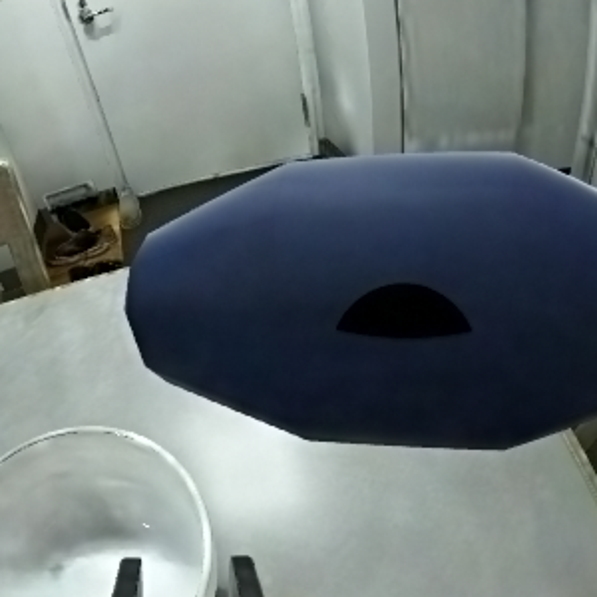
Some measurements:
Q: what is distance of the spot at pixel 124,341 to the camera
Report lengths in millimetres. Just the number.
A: 398
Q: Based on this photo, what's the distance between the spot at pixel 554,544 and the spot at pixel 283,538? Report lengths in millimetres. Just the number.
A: 178
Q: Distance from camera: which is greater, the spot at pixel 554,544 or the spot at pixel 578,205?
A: spot at pixel 554,544
